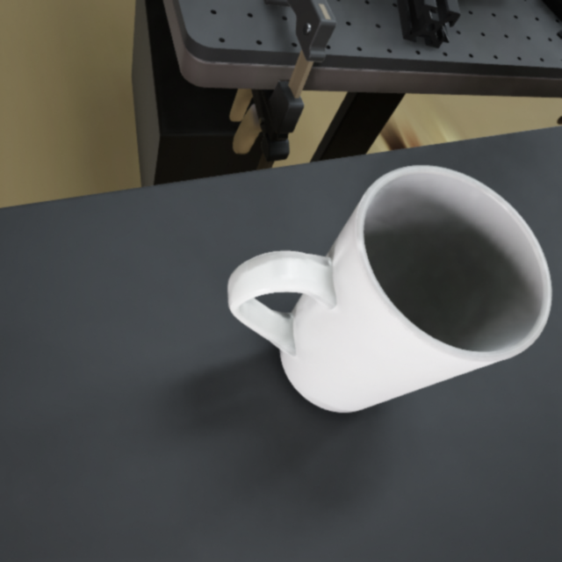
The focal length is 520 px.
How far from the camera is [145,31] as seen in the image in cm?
93.0

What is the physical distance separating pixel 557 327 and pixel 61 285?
32.6 cm

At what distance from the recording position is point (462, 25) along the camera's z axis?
0.506m

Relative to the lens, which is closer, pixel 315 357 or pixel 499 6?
pixel 315 357

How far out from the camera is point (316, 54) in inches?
14.92

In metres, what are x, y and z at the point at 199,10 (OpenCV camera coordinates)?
(-0.064, -0.213, 0.405)

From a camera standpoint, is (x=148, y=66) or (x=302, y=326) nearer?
(x=302, y=326)

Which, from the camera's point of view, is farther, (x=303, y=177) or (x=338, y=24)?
(x=338, y=24)

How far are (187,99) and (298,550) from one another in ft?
2.435

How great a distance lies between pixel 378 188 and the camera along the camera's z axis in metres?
0.201

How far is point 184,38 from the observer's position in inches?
15.64

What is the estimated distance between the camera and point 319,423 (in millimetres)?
283

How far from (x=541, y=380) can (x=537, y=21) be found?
41.9 cm

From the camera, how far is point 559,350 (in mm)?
356

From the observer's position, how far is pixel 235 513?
9.90 inches

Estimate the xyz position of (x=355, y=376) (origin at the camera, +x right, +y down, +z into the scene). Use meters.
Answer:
(0.033, 0.042, 0.228)

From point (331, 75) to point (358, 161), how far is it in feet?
0.377

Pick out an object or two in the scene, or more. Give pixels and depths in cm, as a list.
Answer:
- white mug (452, 282): 25.5 cm
